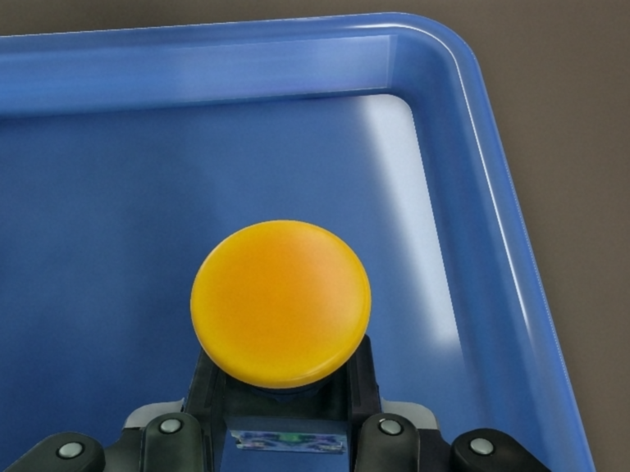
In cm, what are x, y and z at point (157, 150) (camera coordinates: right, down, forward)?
(-7.1, -3.9, 30.0)

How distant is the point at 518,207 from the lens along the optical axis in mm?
254

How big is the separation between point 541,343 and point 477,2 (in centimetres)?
20.2

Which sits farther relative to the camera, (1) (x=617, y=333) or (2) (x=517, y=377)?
(1) (x=617, y=333)

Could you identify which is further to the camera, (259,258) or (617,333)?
(617,333)

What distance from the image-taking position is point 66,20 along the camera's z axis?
0.34 m

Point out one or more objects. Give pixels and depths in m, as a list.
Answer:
- yellow button (308,297): 0.136 m

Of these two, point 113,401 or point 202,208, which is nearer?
point 113,401

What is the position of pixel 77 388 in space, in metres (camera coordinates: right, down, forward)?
(-0.088, 0.056, 0.247)

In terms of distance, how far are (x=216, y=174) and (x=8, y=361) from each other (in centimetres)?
11.2

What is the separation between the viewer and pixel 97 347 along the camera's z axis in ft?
0.83

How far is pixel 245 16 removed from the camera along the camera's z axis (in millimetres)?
345

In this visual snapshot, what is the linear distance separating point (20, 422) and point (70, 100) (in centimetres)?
14.5

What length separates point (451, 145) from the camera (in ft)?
0.92

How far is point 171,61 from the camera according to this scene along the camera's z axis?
0.982 ft

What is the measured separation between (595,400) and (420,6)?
0.701ft

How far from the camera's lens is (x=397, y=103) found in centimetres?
31.4

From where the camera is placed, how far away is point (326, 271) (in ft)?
0.46
